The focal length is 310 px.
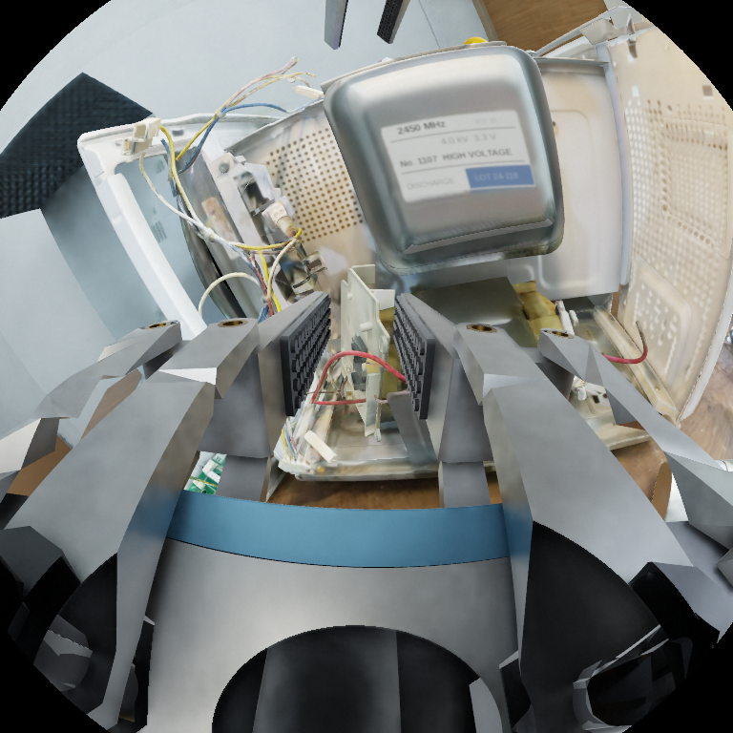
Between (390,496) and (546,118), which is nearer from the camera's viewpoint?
(546,118)

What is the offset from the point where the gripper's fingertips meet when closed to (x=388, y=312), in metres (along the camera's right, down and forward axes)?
(0.019, -0.018, 0.091)

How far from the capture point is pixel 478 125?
0.070 m

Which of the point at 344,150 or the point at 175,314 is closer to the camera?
the point at 344,150

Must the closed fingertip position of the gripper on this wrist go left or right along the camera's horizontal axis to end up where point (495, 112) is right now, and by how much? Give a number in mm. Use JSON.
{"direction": "right", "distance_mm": 42}

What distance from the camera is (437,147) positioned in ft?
0.253

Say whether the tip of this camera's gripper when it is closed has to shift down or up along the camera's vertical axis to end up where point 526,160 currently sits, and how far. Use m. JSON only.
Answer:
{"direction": "up", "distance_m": 0.044}

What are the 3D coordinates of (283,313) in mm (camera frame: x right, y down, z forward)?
(-24, -15, 85)

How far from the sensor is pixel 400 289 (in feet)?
0.862

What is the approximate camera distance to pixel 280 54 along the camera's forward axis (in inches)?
16.16

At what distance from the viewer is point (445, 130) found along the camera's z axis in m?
0.073

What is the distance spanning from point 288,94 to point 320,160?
21.29 inches

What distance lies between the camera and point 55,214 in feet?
1.150

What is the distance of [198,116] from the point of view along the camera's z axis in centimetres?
14.1

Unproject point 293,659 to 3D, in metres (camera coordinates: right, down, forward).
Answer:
(-0.005, 0.019, 0.013)

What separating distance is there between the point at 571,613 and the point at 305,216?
10.41 inches

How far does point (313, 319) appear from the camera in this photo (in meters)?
0.090

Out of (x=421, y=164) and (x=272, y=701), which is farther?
(x=421, y=164)

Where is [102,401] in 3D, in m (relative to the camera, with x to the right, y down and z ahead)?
(-0.713, 0.094, 0.615)

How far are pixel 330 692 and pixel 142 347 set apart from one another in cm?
5.3

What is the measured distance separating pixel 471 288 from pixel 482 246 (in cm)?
11.6

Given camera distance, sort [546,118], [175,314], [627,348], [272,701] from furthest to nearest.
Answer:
[627,348], [175,314], [546,118], [272,701]

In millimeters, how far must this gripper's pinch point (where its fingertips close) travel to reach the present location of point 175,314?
97

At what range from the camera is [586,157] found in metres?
0.155

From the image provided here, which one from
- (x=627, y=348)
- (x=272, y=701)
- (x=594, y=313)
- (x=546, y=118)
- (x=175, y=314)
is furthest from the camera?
(x=594, y=313)

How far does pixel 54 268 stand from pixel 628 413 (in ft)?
3.199

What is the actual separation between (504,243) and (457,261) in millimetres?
20
